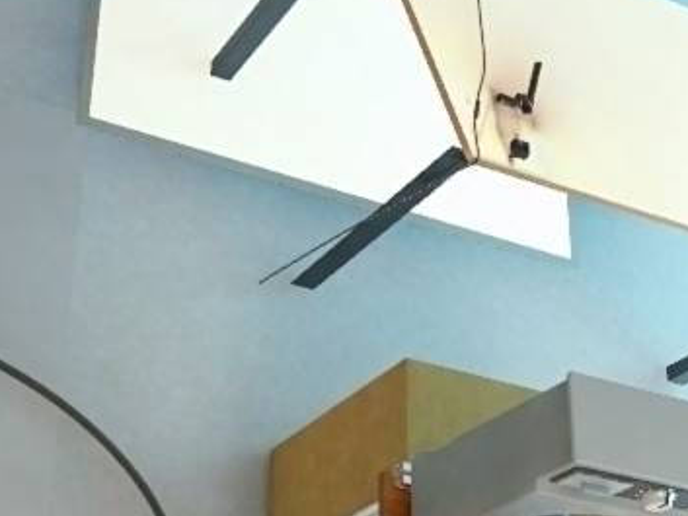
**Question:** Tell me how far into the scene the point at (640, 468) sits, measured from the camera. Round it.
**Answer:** 2.1 m or so.

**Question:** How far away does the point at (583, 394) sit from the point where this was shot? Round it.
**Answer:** Maybe 2.1 m.

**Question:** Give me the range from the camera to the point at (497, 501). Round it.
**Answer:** Close to 2.2 m.

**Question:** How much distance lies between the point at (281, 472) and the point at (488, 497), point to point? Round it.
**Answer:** The distance is about 1.0 m.

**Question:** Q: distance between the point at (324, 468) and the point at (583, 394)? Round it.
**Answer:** Around 1.0 m, point to point.

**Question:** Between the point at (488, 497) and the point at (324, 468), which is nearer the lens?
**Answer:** The point at (488, 497) is closer to the camera.

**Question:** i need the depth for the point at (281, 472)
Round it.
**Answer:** About 3.2 m from the camera.

